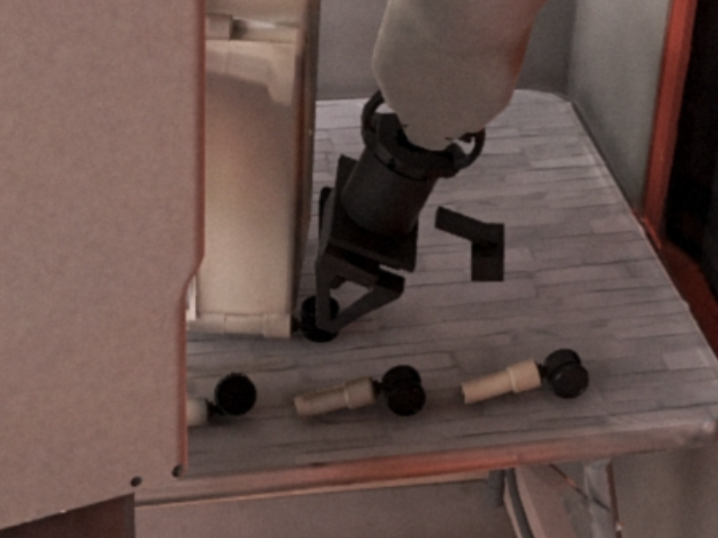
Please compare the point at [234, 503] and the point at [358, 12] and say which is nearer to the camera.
the point at [358, 12]
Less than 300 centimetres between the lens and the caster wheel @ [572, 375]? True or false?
true
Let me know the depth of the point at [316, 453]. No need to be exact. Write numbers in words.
one hundred thirty centimetres
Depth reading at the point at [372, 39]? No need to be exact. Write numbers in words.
one hundred seventy-three centimetres
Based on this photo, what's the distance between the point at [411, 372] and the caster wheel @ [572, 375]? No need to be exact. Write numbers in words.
twelve centimetres
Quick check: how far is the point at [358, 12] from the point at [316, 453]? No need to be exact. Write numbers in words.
fifty-five centimetres
